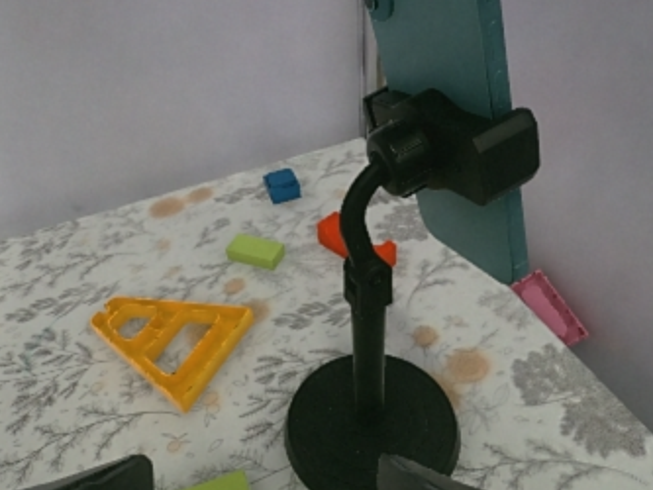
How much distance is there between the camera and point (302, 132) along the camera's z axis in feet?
2.006

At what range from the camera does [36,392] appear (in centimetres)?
35.7

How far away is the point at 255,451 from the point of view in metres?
0.310

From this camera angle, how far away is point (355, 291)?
22.8 cm

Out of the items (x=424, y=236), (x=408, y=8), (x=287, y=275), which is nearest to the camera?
(x=408, y=8)

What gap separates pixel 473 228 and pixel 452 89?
6.0cm

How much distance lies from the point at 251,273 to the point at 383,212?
149 millimetres

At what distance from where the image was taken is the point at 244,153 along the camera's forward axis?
1.962ft

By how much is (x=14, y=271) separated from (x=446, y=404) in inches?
17.15

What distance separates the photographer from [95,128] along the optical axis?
20.35 inches

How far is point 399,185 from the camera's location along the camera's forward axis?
0.617 feet

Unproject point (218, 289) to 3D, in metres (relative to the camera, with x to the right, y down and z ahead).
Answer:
(-0.099, 0.041, 0.435)

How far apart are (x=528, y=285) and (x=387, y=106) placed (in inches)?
10.77

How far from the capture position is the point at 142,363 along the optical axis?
0.371 meters

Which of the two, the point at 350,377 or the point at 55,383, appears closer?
the point at 350,377

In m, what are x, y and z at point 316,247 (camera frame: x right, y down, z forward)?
(-0.011, 0.005, 0.469)

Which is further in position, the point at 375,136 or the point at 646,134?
the point at 646,134
